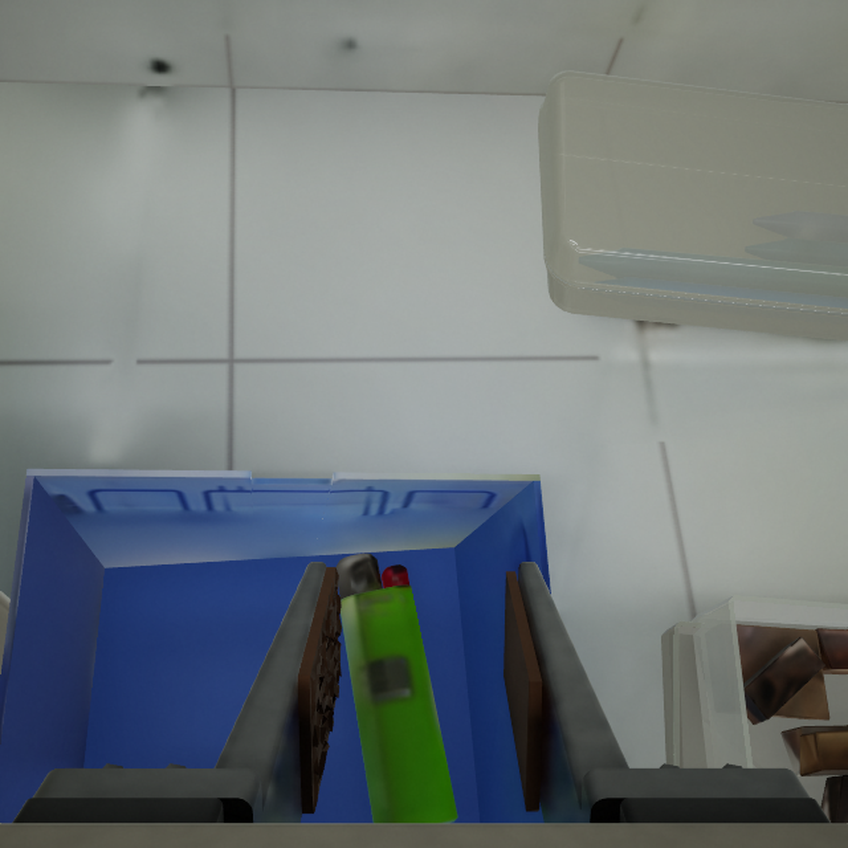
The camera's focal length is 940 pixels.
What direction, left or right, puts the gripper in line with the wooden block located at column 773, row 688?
Right.
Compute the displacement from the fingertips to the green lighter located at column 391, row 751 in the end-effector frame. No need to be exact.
Left: 0.01 metres; down: 0.07 metres; forward: 0.06 metres.
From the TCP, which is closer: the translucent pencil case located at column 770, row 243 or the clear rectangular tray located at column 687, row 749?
The clear rectangular tray.
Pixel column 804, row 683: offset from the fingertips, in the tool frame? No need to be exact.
Right: 0.12 metres; down: 0.06 metres; forward: 0.08 metres.
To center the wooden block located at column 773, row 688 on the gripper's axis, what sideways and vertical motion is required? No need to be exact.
Right: 0.11 metres; down: 0.06 metres.
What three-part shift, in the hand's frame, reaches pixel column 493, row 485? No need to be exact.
Right: 0.02 metres; up: 0.02 metres; forward: 0.05 metres.
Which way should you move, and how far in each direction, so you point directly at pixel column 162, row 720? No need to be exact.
Left: 0.08 metres; down: 0.07 metres.
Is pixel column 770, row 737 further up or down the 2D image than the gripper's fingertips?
Down.
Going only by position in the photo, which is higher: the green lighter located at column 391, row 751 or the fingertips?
The fingertips.
